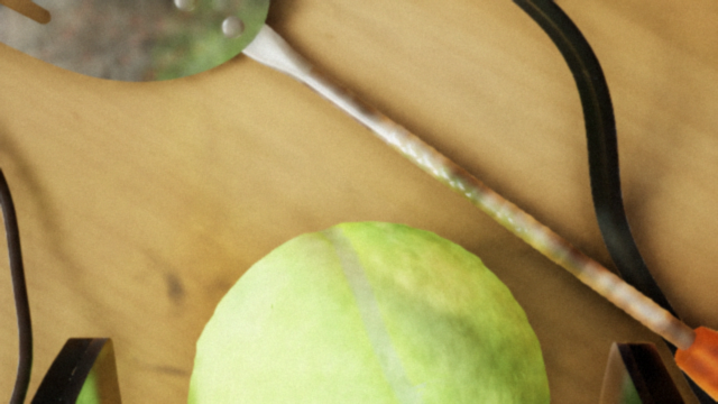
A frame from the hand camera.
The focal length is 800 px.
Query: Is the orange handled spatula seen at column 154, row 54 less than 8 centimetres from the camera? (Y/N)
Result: N
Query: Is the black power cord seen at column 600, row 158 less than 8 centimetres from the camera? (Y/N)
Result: N
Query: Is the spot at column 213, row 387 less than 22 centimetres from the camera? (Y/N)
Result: Y
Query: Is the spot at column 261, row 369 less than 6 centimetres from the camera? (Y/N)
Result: N
